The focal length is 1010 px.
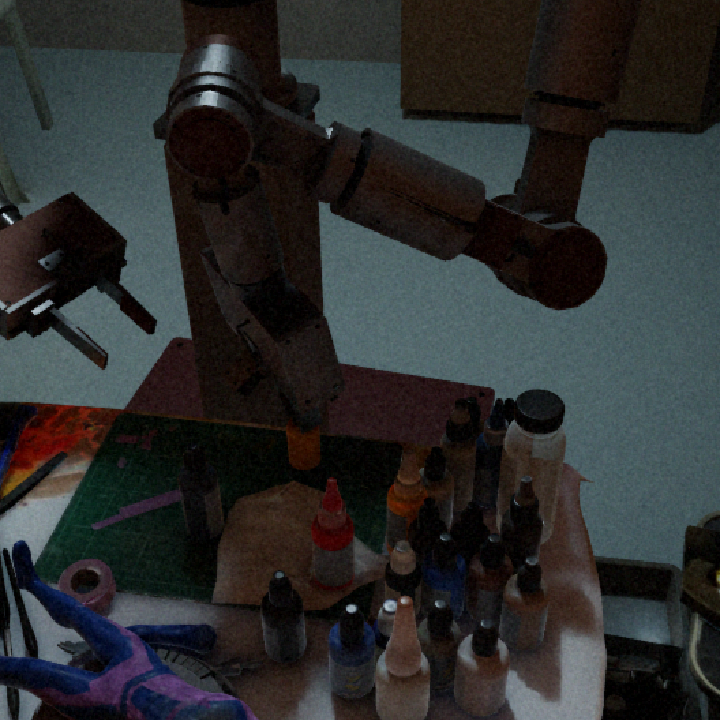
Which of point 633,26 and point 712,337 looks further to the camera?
point 712,337

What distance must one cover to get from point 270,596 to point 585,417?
140.9 centimetres

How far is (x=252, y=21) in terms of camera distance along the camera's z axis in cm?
103.8

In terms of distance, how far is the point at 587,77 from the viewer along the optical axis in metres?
0.83

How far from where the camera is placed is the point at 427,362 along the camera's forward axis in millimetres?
2219

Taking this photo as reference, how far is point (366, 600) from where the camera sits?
2.780ft

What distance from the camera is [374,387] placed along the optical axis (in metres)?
1.68

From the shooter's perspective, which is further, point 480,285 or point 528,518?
point 480,285

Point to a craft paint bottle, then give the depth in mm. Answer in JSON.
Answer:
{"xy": [522, 636], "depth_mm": 797}

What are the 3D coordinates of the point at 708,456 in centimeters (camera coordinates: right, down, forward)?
(68.2, 18.8, 198.0)

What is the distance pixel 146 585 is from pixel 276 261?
303mm

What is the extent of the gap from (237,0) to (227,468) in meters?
0.48

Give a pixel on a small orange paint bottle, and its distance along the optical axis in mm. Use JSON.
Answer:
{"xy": [307, 445], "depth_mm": 940}

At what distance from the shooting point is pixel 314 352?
79.1 cm

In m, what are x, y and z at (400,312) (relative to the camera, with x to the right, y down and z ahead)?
(0.094, -0.110, 2.363)

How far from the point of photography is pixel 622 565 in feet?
5.51

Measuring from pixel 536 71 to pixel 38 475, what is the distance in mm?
589

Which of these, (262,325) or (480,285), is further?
(480,285)

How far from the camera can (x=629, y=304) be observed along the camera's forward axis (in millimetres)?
2377
